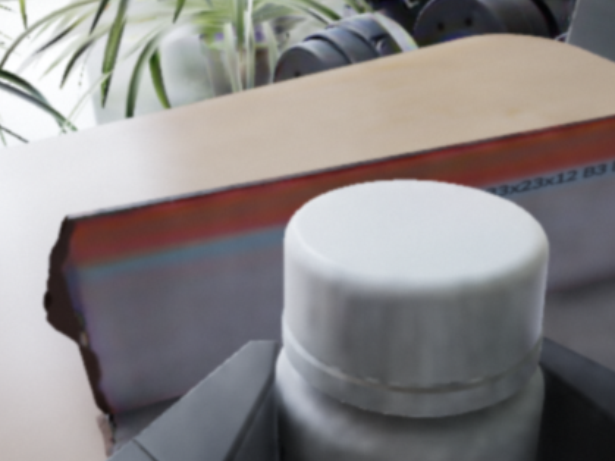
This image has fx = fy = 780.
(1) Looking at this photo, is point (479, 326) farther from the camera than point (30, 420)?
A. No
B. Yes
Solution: A
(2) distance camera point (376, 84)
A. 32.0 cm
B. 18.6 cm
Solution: A
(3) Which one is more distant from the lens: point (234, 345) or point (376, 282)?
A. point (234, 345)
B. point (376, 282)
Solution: A
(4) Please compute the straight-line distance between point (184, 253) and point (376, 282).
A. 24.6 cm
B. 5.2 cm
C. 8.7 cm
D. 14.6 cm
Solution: C
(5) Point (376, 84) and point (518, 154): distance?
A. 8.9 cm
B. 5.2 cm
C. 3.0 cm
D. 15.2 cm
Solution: D
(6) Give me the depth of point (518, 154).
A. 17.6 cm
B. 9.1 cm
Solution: A
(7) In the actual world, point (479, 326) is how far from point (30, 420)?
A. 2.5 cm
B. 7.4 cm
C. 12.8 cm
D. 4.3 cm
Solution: C
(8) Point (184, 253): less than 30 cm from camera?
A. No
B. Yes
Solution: B
